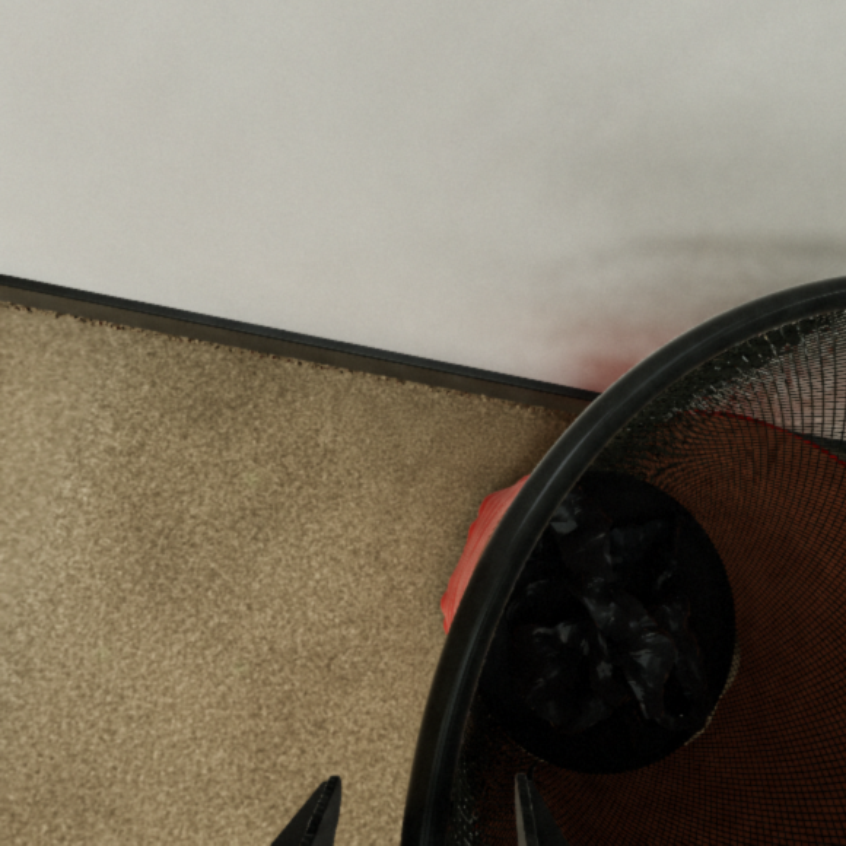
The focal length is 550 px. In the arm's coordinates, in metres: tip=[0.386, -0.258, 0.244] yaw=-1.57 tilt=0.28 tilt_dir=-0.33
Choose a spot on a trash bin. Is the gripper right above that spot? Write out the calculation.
Trash bin: pixel (800, 512)
Spot straight below the gripper: (419, 595)
Error right in the image ~ 0.188 m
Error up in the image ~ 0.054 m
Image right, in the arm's axes = (cos(yaw), sin(yaw)) = (cos(-1.57), sin(-1.57)) = (0.001, -1.000)
Image up, in the arm's axes = (-sin(yaw), cos(yaw)) = (1.000, 0.001)
Move = error right * image right + error up * image up = 0.188 * (0.001, -1.000) + 0.054 * (1.000, 0.001) = (0.054, -0.188) m
Goal = tip + move = (0.386, -0.258) + (0.054, -0.188) = (0.440, -0.446) m
Length of the move = sqrt(0.054**2 + (-0.188)**2) = 0.196 m
Lined up (within 0.02 m)? 0.196 >= 0.02, so no
